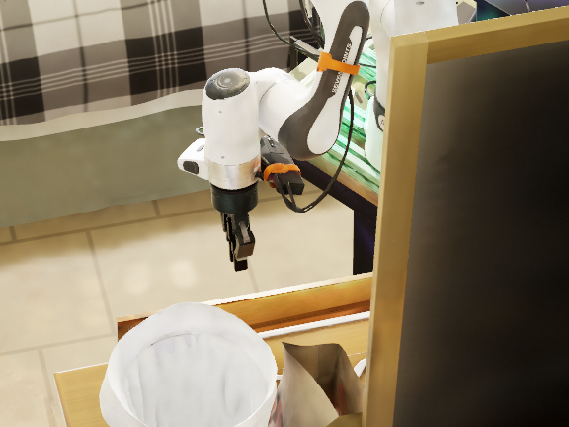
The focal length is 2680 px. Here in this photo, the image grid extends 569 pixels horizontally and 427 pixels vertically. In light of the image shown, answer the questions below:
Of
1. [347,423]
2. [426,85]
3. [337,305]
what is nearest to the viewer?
[426,85]

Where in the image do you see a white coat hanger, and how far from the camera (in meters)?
[261, 335], 4.353 meters

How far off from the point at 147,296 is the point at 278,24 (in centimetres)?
63.5

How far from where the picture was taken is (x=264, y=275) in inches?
220.63

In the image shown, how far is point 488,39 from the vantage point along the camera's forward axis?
10.817 feet

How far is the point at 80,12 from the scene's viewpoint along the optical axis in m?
5.314

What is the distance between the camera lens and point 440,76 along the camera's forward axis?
334.1 centimetres

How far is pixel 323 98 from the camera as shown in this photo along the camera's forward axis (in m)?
4.117

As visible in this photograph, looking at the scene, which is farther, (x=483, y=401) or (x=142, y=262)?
(x=142, y=262)

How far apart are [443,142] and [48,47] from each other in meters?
2.007

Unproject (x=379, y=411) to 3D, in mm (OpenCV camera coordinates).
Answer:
(138, 287, 3886)

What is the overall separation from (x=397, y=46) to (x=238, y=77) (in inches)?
35.26

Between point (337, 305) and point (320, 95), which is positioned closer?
point (320, 95)

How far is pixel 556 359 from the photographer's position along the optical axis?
3.908 m

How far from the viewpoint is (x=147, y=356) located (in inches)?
156.30

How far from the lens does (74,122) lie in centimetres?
549.1

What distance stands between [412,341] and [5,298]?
1933mm

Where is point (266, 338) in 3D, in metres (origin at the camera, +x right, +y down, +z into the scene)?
(-0.030, 0.203, 4.355)
